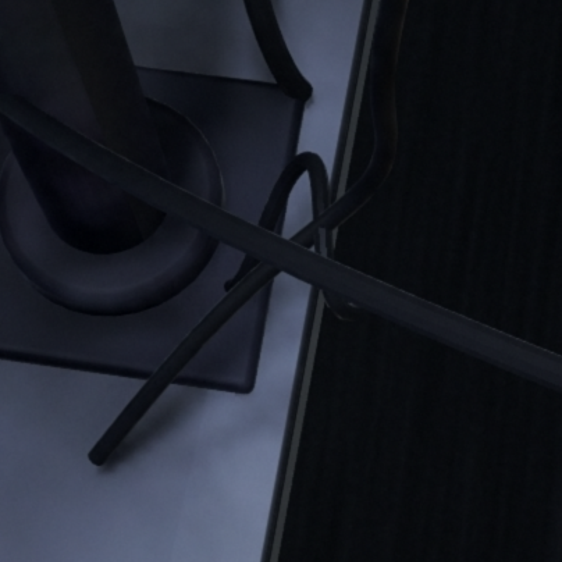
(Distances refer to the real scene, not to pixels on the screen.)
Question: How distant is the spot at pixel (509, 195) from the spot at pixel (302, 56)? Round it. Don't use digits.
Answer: three feet

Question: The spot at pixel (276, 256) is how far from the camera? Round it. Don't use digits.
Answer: one foot

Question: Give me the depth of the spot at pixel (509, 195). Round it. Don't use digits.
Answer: four feet

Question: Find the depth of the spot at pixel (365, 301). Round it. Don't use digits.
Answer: one foot

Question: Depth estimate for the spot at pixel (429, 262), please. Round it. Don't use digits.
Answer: four feet

